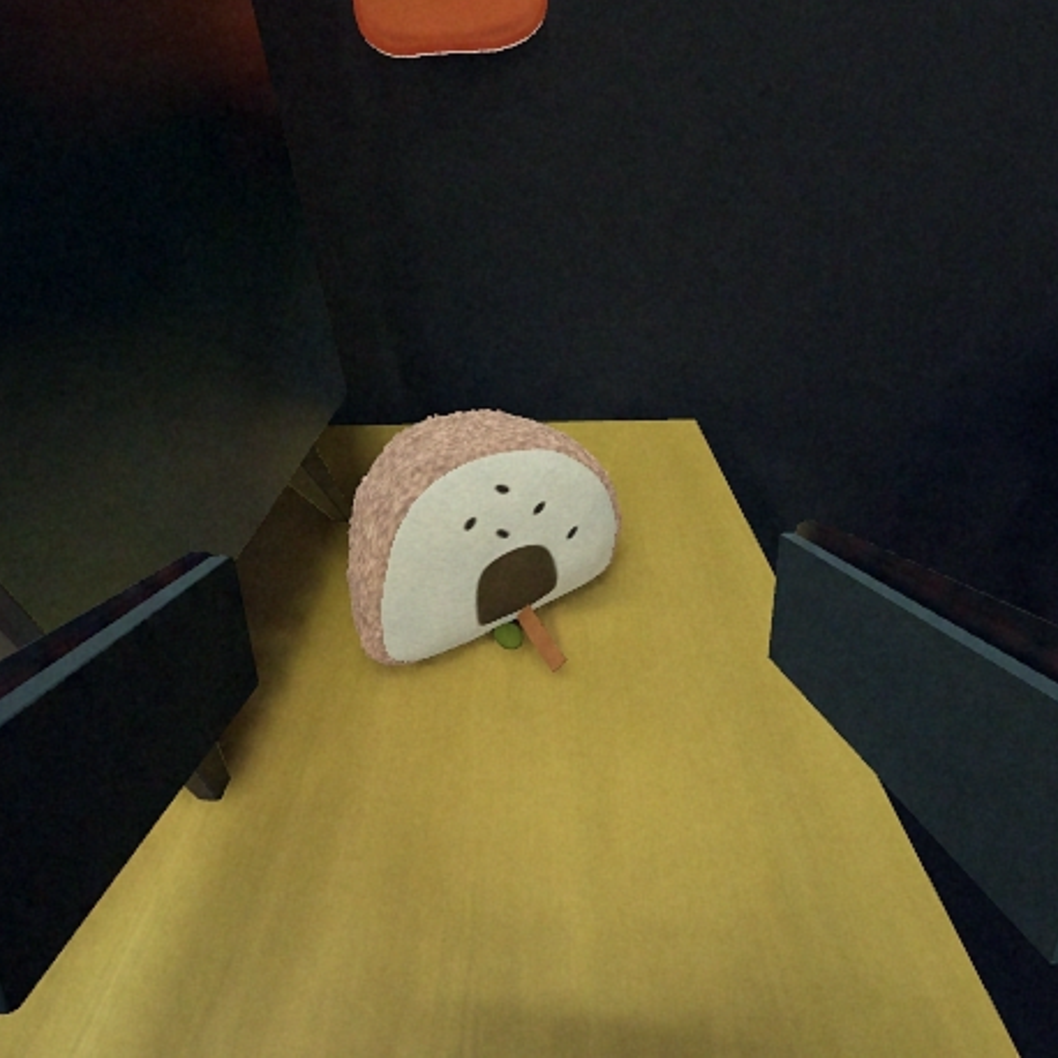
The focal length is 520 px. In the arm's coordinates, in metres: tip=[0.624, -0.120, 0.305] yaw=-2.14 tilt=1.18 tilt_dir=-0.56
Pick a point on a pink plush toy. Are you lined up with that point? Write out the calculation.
Pink plush toy: pixel (449, 564)
Going straight down, the gripper lands at: (530, 988)
Error right in the picture ≈ -0.039 m
Error up in the picture ≈ 0.197 m
Picture right, in the arm's axes = (cos(yaw), sin(yaw)) = (cos(-2.14), sin(-2.14)) = (-0.539, -0.842)
Picture up, in the arm's axes = (-sin(yaw), cos(yaw)) = (0.842, -0.539)
Move = error right · picture right + error up · picture up = -0.039 · (-0.539, -0.842) + 0.197 · (0.842, -0.539) = (0.187, -0.073) m
New position = tip + move = (0.624, -0.120) + (0.187, -0.073) = (0.811, -0.193) m
Distance to move = √(0.187² + (-0.073)²) = 0.201 m
Lined up (within 0.02 m)? 0.201 ≥ 0.02, so no
